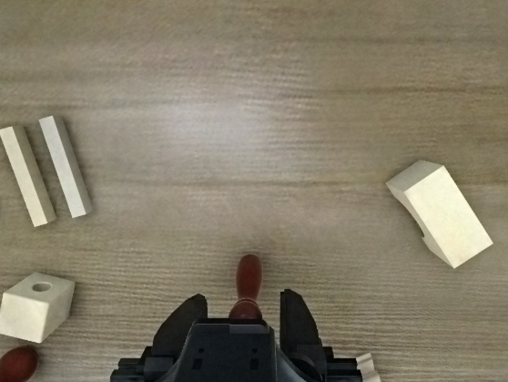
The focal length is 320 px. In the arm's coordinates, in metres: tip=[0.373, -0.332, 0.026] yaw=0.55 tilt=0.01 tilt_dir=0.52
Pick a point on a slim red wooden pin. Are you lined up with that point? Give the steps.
Slim red wooden pin: pixel (248, 289)
Where the gripper would land: (249, 267)
Gap right in the image ≈ 0.001 m
Gap up in the image ≈ 0.008 m, ignoring height (the point only appears below the landing spot because of the viewpoint)
Image right, in the arm's axes = (cos(yaw), sin(yaw)) = (cos(0.55), sin(0.55)) = (0.853, 0.523)
Image up, in the arm's axes = (-sin(yaw), cos(yaw)) = (-0.523, 0.853)
Move = gap right × image right + gap up × image up = 0.001 × (0.853, 0.523) + 0.008 × (-0.523, 0.853) = (-0.003, 0.007) m
Target = tip + move = (0.373, -0.332) + (-0.003, 0.007) = (0.370, -0.325) m
Length of the move = √((-0.003)² + 0.007²) = 0.008 m
Lined up (within 0.02 m)? 0.008 < 0.02, so yes
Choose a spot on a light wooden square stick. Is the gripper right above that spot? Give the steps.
Light wooden square stick: pixel (37, 187)
Where the gripper would land: (249, 267)
Gap right in the image ≈ -0.143 m
Gap up in the image ≈ 0.062 m
Image right, in the arm's axes = (cos(yaw), sin(yaw)) = (cos(0.55), sin(0.55)) = (0.853, 0.523)
Image up, in the arm's axes = (-sin(yaw), cos(yaw)) = (-0.523, 0.853)
Move = gap right × image right + gap up × image up = -0.143 × (0.853, 0.523) + 0.062 × (-0.523, 0.853) = (-0.154, -0.022) m
Target = tip + move = (0.373, -0.332) + (-0.154, -0.022) = (0.219, -0.354) m
Length of the move = √((-0.154)² + (-0.022)²) = 0.156 m
Lined up (within 0.02 m)? 0.156 ≥ 0.02, so no
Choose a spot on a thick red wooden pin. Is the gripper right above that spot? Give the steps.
Thick red wooden pin: pixel (14, 375)
Where the gripper would land: (249, 267)
Gap right in the image ≈ -0.160 m
Gap up in the image ≈ -0.066 m
Image right, in the arm's axes = (cos(yaw), sin(yaw)) = (cos(0.55), sin(0.55)) = (0.853, 0.523)
Image up, in the arm's axes = (-sin(yaw), cos(yaw)) = (-0.523, 0.853)
Move = gap right × image right + gap up × image up = -0.160 × (0.853, 0.523) + (-0.066) × (-0.523, 0.853) = (-0.102, -0.140) m
Target = tip + move = (0.373, -0.332) + (-0.102, -0.140) = (0.271, -0.472) m
Length of the move = √((-0.102)² + (-0.140)²) = 0.173 m
Lined up (within 0.02 m)? 0.173 ≥ 0.02, so no
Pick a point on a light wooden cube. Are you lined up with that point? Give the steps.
Light wooden cube: pixel (50, 295)
Where the gripper would land: (249, 267)
Gap right in the image ≈ -0.130 m
Gap up in the image ≈ -0.008 m
Image right, in the arm's axes = (cos(yaw), sin(yaw)) = (cos(0.55), sin(0.55)) = (0.853, 0.523)
Image up, in the arm's axes = (-sin(yaw), cos(yaw)) = (-0.523, 0.853)
Move = gap right × image right + gap up × image up = -0.130 × (0.853, 0.523) + (-0.008) × (-0.523, 0.853) = (-0.107, -0.075) m
Target = tip + move = (0.373, -0.332) + (-0.107, -0.075) = (0.266, -0.407) m
Length of the move = √((-0.107)² + (-0.075)²) = 0.131 m
Lined up (within 0.02 m)? 0.131 ≥ 0.02, so no
